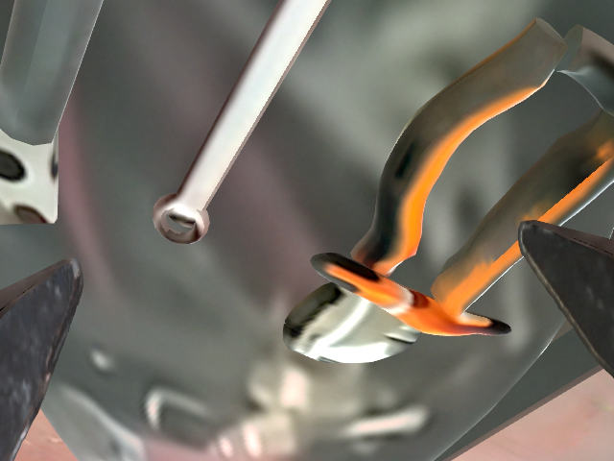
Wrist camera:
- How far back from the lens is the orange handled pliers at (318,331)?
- 28.5 cm.
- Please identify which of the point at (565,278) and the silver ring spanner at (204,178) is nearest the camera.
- The point at (565,278).
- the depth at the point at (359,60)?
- 20.6 cm.
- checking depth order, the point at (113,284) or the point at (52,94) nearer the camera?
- The point at (52,94).
